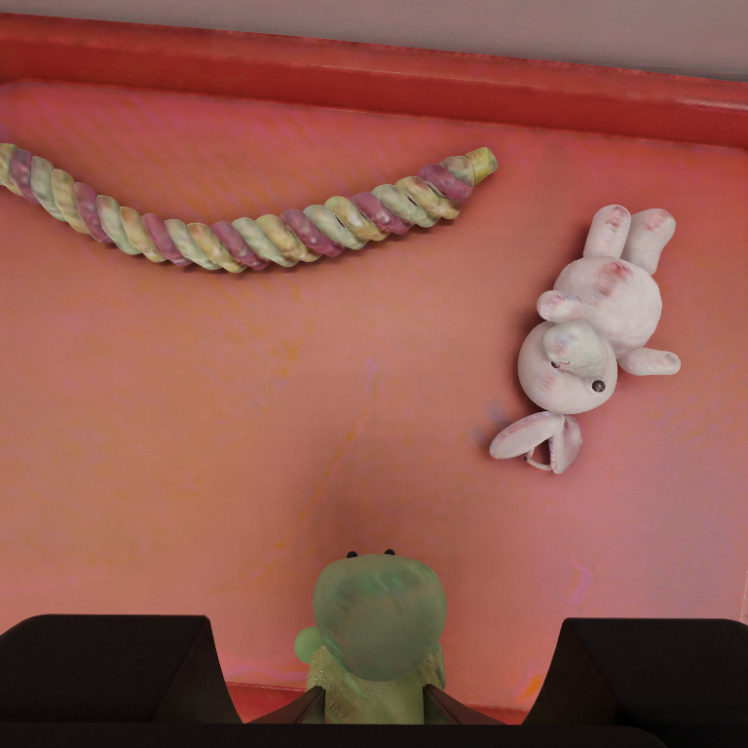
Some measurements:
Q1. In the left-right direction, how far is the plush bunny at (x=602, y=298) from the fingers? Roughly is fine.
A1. About 3 in right.

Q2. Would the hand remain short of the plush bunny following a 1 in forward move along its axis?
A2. yes

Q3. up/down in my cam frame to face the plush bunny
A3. The answer is up.

